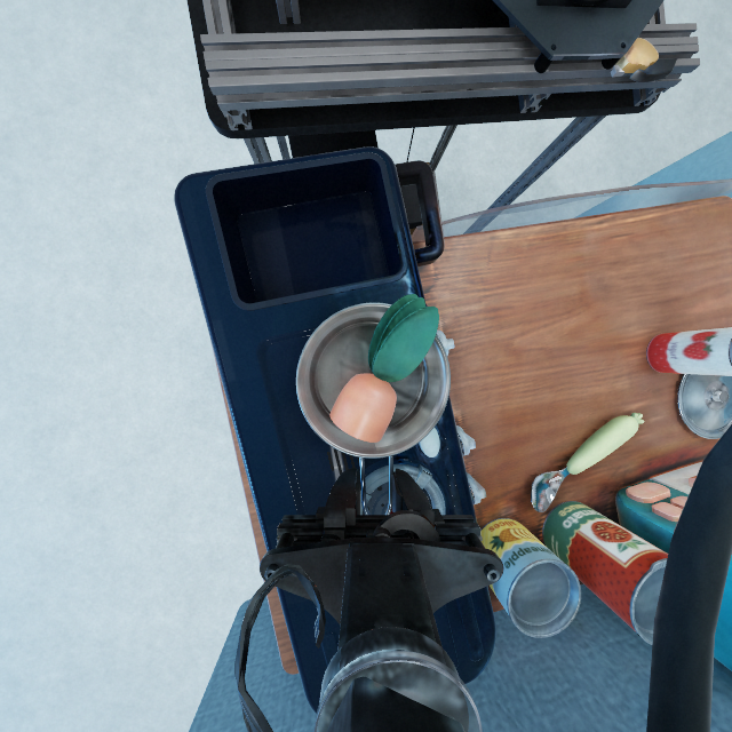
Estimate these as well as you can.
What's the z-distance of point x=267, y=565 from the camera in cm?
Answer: 10.2 cm
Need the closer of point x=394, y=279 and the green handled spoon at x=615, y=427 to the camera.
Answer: point x=394, y=279
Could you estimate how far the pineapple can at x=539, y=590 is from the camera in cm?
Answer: 21.0 cm
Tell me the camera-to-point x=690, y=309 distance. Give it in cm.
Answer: 27.5 cm
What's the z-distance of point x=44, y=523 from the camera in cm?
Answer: 83.3 cm
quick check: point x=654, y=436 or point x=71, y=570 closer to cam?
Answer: point x=654, y=436
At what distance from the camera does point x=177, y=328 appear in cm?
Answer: 86.1 cm
